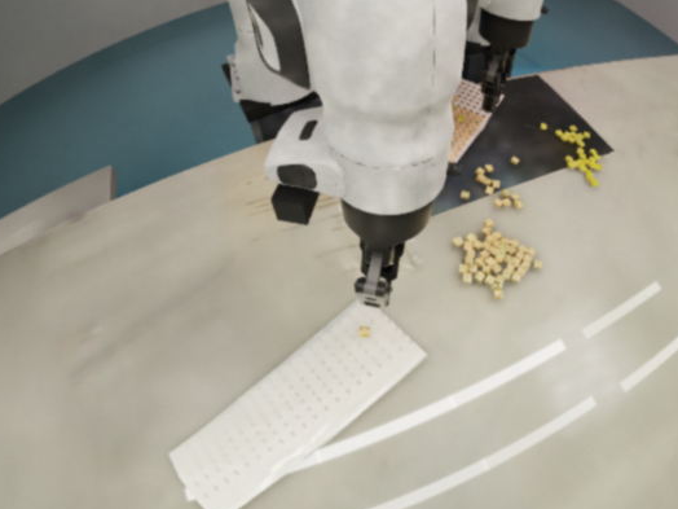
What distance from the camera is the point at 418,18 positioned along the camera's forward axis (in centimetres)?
15.7

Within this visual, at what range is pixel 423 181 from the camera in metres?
0.252

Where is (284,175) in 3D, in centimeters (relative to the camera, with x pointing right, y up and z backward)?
(-3.9, 5.7, -28.4)

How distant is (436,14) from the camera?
0.158 m

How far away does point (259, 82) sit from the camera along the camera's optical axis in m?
0.638

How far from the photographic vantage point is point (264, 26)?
0.222 metres

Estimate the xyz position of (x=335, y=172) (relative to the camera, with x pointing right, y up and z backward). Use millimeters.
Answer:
(-2, 53, -257)

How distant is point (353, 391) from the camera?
16.22 inches

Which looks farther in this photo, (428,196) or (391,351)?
(391,351)

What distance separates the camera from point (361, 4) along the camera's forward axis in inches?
6.06

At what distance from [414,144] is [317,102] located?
0.521 m

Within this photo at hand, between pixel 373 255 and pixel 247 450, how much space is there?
24.5 cm

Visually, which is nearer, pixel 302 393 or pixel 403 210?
pixel 403 210

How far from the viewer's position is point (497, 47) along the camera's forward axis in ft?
1.535

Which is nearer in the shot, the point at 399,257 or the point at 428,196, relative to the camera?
the point at 428,196

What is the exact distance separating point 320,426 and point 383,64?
34.9cm

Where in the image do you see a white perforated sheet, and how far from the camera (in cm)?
(346, 358), 43.3 cm

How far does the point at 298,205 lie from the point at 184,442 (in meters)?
0.298
